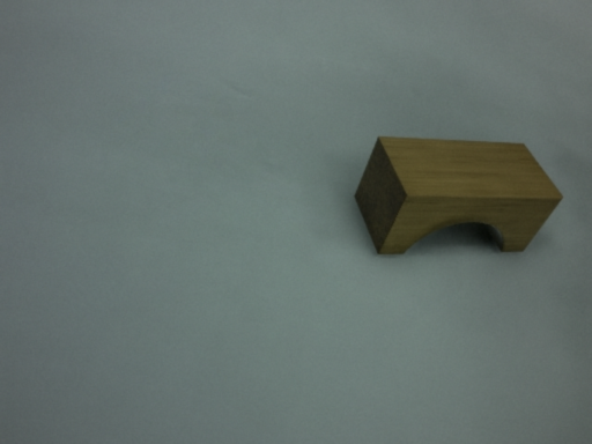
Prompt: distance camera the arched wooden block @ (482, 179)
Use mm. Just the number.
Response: 192

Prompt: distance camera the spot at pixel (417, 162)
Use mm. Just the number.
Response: 190

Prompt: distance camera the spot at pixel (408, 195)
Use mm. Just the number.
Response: 178

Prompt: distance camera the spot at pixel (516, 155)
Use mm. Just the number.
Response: 207

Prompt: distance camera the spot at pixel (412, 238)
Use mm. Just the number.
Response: 193

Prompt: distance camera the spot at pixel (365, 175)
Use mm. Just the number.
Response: 205

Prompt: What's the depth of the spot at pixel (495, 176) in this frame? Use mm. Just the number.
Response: 195

